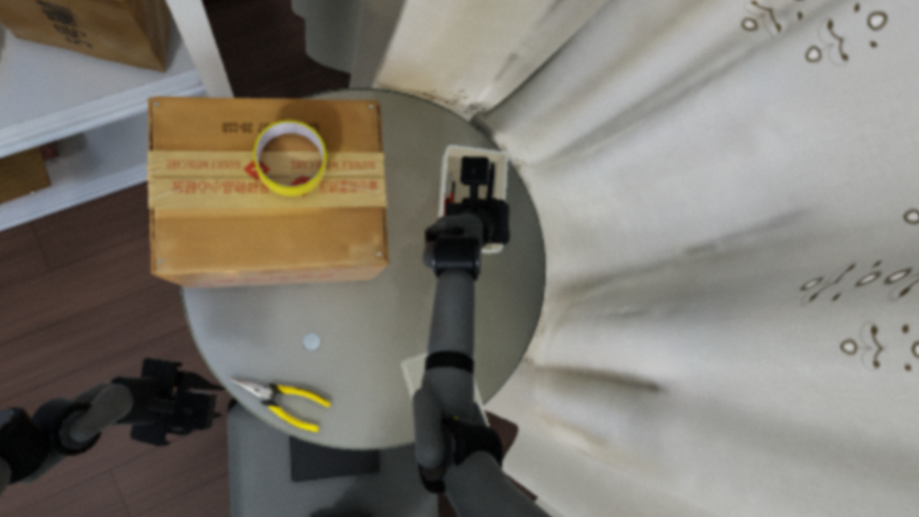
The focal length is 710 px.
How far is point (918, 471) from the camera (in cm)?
44.7
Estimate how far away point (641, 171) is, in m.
0.809
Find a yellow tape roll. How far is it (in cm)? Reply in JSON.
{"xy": [274, 128], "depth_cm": 85.5}
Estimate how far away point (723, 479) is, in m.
0.633
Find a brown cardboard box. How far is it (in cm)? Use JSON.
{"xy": [201, 190], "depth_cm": 86.2}
